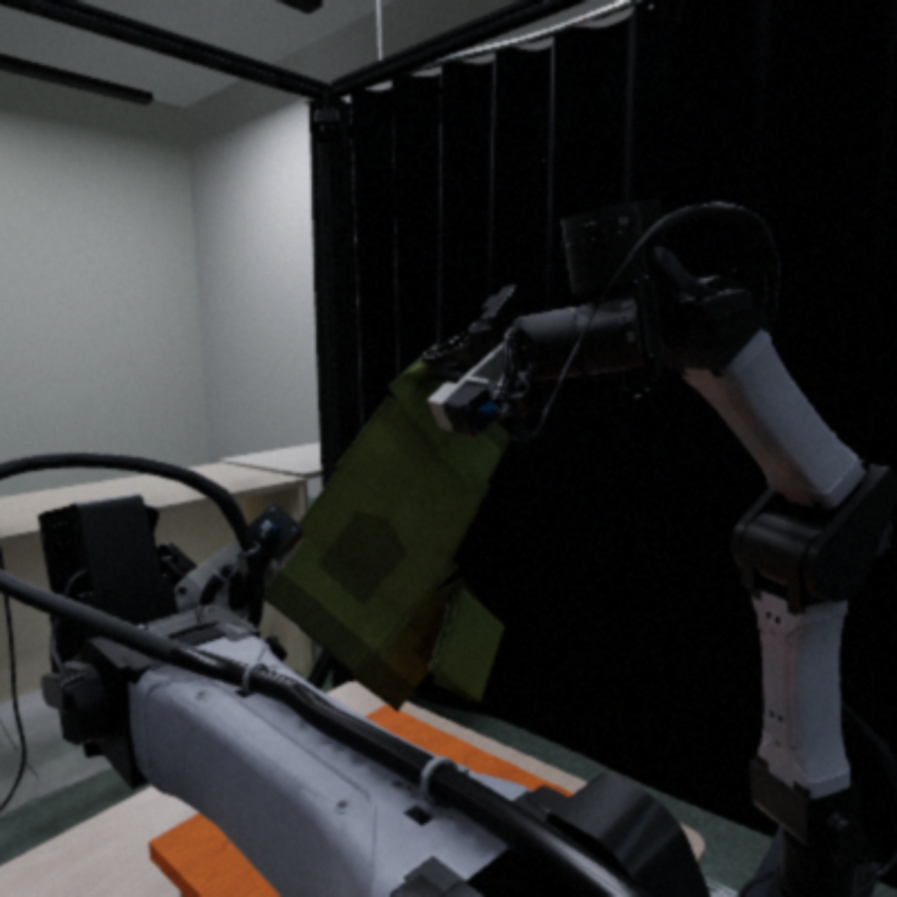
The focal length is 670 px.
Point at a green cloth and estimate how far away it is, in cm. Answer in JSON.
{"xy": [393, 613], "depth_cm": 70.3}
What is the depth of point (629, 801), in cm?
18.3
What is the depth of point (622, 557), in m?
1.88
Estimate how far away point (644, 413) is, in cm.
178.3
